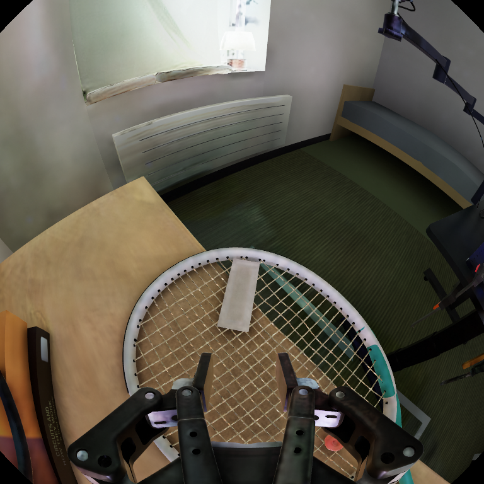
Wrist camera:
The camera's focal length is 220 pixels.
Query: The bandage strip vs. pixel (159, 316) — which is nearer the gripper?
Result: bandage strip
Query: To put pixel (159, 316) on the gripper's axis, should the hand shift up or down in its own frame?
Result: down
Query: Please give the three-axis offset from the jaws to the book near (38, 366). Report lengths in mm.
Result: left 253; down 73; forward 14
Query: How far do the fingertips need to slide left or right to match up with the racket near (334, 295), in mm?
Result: right 114
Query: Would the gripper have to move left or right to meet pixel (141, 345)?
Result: left
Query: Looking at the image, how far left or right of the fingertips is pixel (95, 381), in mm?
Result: left 177
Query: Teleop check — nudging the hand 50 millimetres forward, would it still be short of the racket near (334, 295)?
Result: Yep.
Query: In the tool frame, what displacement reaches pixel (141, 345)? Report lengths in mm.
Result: left 121; down 49; forward 83
